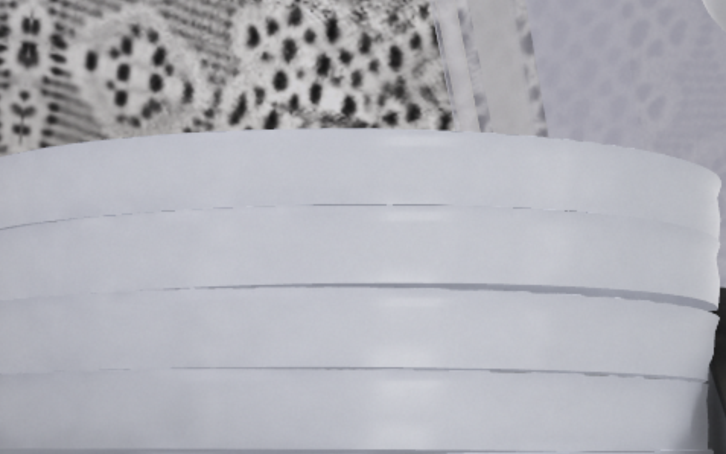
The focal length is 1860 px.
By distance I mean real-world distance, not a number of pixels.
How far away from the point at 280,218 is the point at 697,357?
4.6 cm

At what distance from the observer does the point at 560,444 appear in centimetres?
16.4

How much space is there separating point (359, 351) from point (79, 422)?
2.6 centimetres

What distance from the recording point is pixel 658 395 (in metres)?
0.17

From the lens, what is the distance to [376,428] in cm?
15.8

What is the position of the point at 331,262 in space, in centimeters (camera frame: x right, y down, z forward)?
(-0.3, 0.3, 15.9)

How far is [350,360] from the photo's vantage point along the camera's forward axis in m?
0.16

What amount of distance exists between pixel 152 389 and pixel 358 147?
2.8cm

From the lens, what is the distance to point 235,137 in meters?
0.16

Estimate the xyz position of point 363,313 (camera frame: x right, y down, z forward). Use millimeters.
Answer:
(0, 7, 159)

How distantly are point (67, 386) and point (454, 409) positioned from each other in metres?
0.04

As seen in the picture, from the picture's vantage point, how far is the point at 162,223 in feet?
0.53

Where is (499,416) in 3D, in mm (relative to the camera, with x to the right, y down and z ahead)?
(12, 16, 161)

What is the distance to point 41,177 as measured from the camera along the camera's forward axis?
0.561 ft

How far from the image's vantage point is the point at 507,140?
164mm

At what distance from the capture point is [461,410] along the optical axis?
0.526 ft
